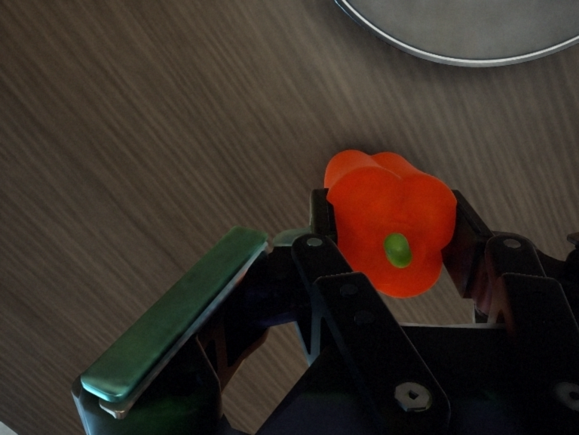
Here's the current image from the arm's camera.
Tell me the distance from the camera to the point at (133,356). Measure in centimeters. 8.1
Would the point at (191,254) be farther from the viewpoint than the point at (436,1)? Yes or no? Yes
Distance of the point at (503,78) from the lens in centimeters? 18.1
Is the point at (148,334) or the point at (578,324) the nearer one? point at (148,334)
From this vantage point, how far off is the point at (388,313) in centimeters? 9.2
